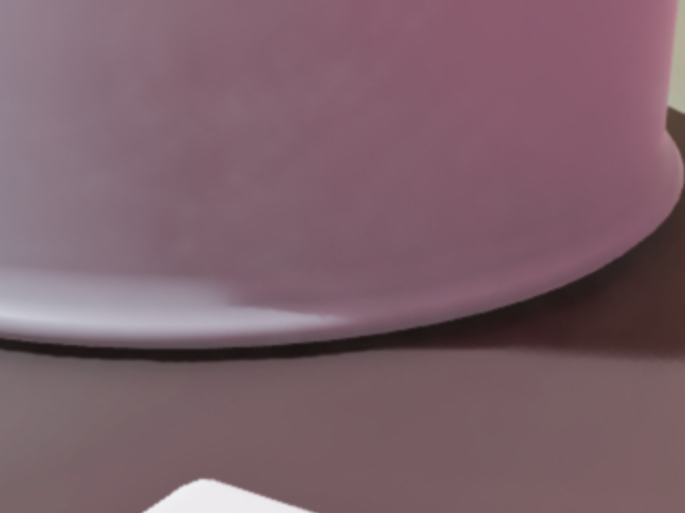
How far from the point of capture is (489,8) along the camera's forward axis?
27.2 cm

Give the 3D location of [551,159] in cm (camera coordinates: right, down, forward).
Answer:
(3.1, -1.5, 29.1)

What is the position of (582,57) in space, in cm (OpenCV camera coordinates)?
(3.6, -3.0, 28.9)

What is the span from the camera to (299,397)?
10.45 inches

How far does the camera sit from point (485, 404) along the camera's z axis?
26.4cm

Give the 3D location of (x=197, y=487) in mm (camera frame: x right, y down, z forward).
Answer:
(-15, 23, 201)

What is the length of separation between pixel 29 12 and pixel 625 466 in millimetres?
98

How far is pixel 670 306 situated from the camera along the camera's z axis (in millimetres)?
295

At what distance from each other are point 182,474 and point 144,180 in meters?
0.045

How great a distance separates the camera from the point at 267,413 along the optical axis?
261 millimetres

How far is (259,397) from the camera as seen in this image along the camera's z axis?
0.871ft

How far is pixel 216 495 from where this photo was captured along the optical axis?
0.199m

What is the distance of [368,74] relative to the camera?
10.54 inches

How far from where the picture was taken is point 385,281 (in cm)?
28.2
